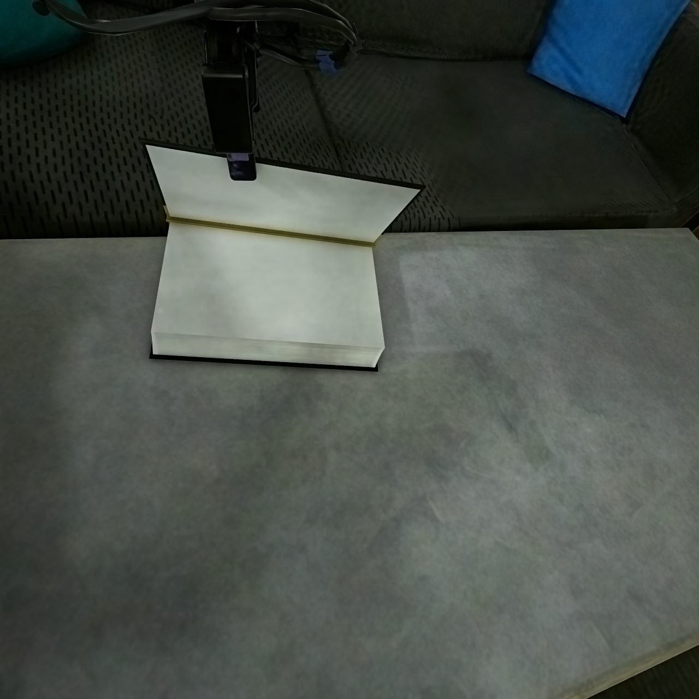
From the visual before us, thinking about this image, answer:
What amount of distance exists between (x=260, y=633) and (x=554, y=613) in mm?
270

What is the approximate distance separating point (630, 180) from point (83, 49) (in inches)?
43.10

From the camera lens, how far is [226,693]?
338 millimetres

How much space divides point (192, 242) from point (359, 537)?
13.78 inches

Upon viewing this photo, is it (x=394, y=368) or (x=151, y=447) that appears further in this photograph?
(x=394, y=368)

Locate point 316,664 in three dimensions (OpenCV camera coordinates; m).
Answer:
(-0.026, 0.249, 0.360)

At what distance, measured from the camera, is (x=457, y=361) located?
0.555 meters

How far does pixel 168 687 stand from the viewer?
1.088 feet

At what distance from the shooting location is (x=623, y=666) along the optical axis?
0.415 m

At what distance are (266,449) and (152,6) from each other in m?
0.871

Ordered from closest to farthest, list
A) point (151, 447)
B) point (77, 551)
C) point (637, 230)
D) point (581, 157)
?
point (77, 551) < point (151, 447) < point (637, 230) < point (581, 157)

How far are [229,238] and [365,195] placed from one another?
17.0cm

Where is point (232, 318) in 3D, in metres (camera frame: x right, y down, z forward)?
(-0.117, -0.032, 0.458)

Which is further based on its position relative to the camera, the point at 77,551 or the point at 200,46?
the point at 200,46

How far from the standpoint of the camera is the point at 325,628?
375 millimetres

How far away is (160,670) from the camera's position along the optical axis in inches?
13.20

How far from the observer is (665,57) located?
1012 millimetres

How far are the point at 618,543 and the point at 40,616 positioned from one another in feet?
1.740

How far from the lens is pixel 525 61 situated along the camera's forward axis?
3.743 feet

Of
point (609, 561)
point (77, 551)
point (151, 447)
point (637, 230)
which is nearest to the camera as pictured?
point (77, 551)

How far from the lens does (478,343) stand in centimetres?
57.9

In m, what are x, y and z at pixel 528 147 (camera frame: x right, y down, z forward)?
(0.384, -0.432, 0.977)
